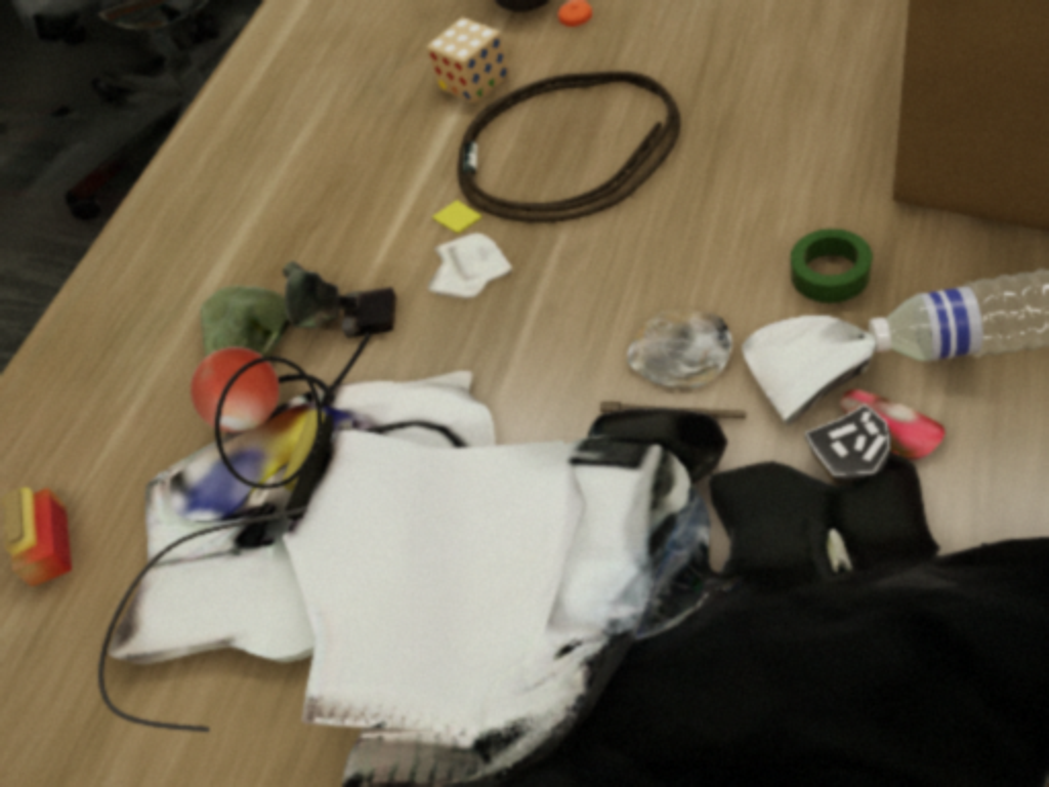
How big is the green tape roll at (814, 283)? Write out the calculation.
True size ≈ 6.3 cm
Opposite edges: (790, 266), (870, 266)
Size in the image = 870 - 790 = 80 px
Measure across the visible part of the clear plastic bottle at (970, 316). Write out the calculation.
True size ≈ 5.7 cm
Opposite edges: (965, 282), (976, 356)
Size in the image = √((976 - 965)² + (356 - 282)²) = 75 px
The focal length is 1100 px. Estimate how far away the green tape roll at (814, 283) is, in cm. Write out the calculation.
Depth = focal length · true size / size in the image = 1100 · 6.3 / 80 = 86.6 cm
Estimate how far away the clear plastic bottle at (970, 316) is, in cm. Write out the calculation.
Depth = focal length · true size / size in the image = 1100 · 5.7 / 75 = 83.6 cm
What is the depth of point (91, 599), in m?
0.880
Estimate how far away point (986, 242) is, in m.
0.919
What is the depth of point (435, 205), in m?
1.083
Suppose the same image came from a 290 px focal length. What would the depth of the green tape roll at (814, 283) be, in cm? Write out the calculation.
Depth = focal length · true size / size in the image = 290 · 6.3 / 80 = 22.8 cm
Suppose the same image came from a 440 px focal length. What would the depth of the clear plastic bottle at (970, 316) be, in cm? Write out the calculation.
Depth = focal length · true size / size in the image = 440 · 5.7 / 75 = 33.4 cm
